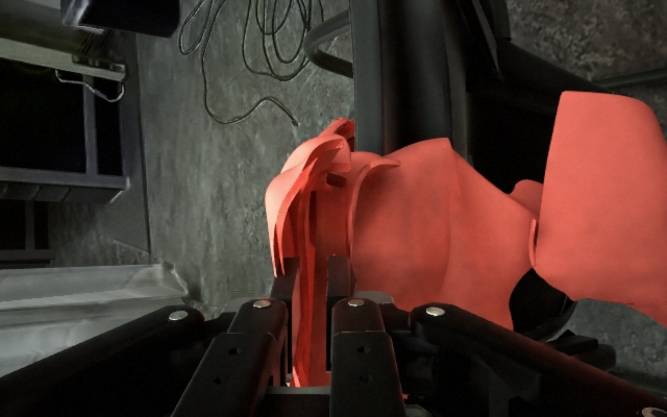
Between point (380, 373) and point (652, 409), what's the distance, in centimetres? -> approximately 4.3 centimetres
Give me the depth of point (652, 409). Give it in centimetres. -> approximately 8.0 centimetres
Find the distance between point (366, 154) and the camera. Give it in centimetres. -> approximately 20.5 centimetres
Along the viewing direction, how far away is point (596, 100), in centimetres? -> approximately 23.0 centimetres
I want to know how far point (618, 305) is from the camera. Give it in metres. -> approximately 1.037 metres
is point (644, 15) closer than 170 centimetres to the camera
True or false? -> true
